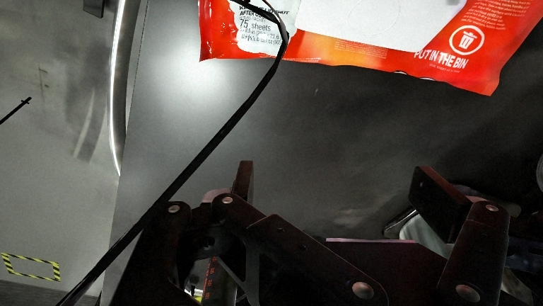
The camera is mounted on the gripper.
measured depth of the spot at <501, 35>: 229 mm
distance camera to the spot at <523, 25>: 228 mm
straight-line distance the spot at <523, 25> to the curved metal bar at <121, 62>: 439 mm
nearer of the spot at <180, 74> and the spot at <512, 24>: the spot at <512, 24>
